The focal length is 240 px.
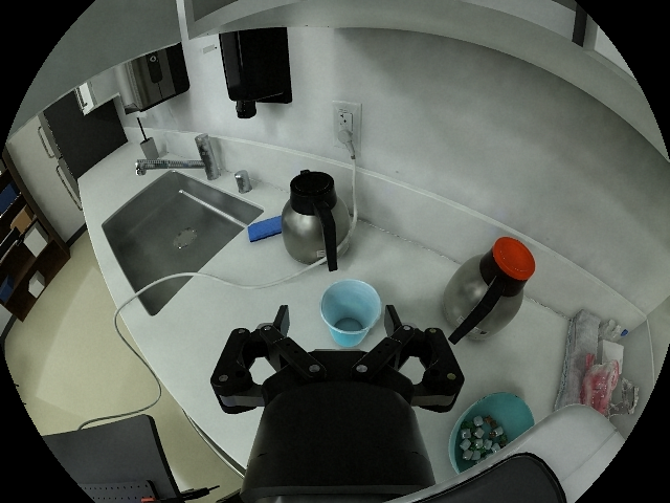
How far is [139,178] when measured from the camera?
2.993ft

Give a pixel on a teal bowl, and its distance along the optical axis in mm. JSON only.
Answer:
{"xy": [506, 414], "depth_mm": 290}

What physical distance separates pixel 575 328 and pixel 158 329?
101.0cm

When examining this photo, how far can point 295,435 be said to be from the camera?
0.061 meters

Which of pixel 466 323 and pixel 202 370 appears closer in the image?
pixel 466 323

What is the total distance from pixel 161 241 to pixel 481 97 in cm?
111.8

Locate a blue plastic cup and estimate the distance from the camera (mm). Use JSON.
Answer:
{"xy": [348, 326], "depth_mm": 448}

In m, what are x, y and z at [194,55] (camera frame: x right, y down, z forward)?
(-0.482, -0.672, 0.520)

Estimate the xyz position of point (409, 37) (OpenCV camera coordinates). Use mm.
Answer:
(129, -369, 281)

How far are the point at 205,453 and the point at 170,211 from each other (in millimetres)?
1269

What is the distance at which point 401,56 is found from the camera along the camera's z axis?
1.035ft

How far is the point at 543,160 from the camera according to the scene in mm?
289

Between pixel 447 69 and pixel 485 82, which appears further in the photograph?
pixel 447 69

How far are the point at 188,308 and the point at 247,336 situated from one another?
42.8 cm

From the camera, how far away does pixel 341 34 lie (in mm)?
330

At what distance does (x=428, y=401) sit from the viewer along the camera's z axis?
108mm

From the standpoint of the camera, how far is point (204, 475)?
723 mm

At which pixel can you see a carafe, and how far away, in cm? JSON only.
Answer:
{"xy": [485, 305], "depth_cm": 29.9}

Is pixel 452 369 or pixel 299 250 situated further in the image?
pixel 299 250

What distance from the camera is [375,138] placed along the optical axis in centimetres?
47.2
